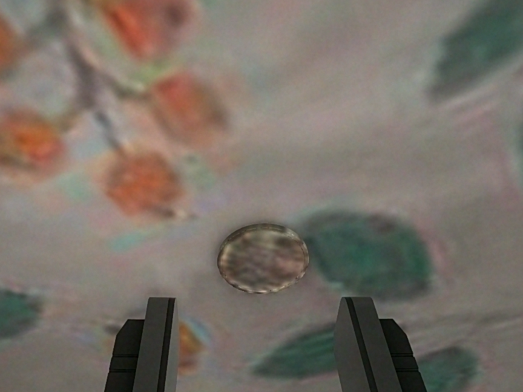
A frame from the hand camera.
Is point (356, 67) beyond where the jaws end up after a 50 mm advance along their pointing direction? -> no
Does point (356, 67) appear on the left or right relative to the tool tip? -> right
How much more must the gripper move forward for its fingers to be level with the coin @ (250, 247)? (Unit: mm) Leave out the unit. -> 18
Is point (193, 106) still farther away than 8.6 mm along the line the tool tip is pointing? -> yes
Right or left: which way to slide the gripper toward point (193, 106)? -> left
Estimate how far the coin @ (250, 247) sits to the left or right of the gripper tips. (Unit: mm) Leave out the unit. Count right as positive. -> -2
